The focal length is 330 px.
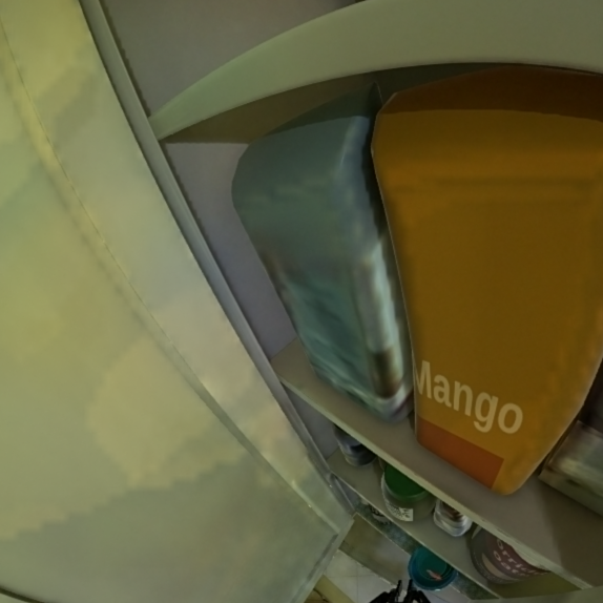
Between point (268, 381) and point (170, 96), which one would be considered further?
point (268, 381)

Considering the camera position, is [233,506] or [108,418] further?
[233,506]

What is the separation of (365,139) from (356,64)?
74mm

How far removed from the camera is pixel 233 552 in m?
0.353

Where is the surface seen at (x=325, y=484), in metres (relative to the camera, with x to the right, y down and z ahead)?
(0.041, 0.325, 0.526)

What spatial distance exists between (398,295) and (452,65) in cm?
28.7

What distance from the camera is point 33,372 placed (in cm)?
16.8

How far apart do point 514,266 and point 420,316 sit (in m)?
0.065

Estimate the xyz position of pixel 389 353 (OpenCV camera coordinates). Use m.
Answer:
(0.061, 0.035, 0.222)

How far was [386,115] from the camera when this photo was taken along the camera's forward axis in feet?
0.427

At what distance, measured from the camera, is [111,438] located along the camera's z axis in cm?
21.9

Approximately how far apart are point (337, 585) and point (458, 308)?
1151mm

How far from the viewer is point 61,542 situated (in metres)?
0.170

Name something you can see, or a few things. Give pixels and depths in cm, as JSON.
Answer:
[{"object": "green-lidded jar", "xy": [421, 506], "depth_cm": 36.9}, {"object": "orange mango container", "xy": [499, 163], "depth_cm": 8.8}]

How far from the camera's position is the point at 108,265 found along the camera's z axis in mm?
208

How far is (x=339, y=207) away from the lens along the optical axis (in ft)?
0.533

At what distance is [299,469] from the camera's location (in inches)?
17.56

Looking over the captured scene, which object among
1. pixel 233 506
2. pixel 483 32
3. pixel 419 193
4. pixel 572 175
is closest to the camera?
pixel 483 32
